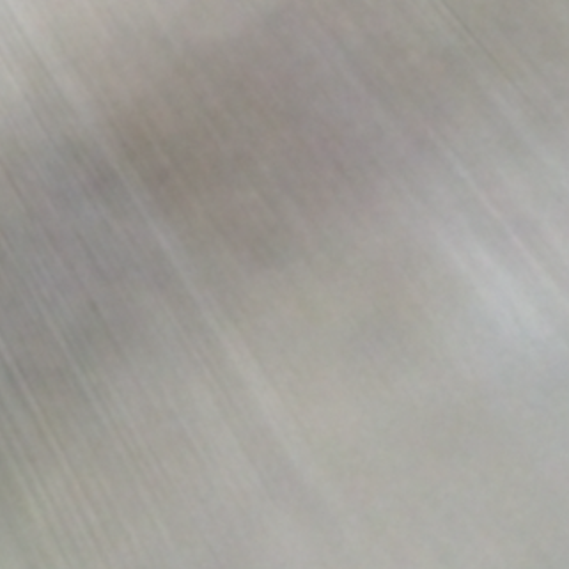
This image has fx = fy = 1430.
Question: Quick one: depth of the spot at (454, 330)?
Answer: It's 49.7 centimeters away.

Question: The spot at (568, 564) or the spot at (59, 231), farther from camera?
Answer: Farther: the spot at (59, 231)

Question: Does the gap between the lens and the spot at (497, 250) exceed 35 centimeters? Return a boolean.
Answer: true

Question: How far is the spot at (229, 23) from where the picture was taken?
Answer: Depth: 57.0 centimeters.

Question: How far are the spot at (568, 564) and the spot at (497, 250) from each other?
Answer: Around 11.1 centimeters.

